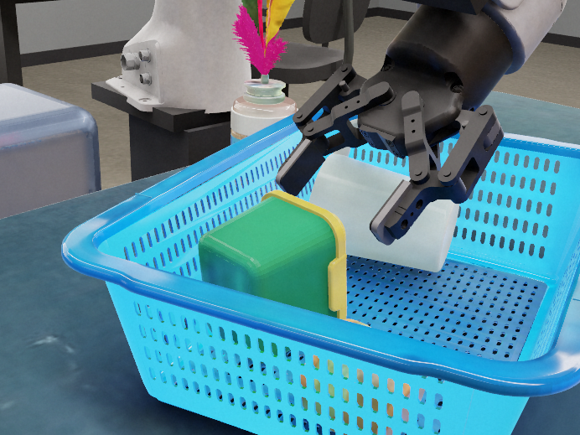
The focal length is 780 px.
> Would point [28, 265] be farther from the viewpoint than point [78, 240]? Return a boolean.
true
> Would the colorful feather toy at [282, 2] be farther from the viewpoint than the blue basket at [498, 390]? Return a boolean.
true
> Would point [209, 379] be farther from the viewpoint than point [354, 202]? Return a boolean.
false
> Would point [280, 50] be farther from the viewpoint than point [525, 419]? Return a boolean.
true
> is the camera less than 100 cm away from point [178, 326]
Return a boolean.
true
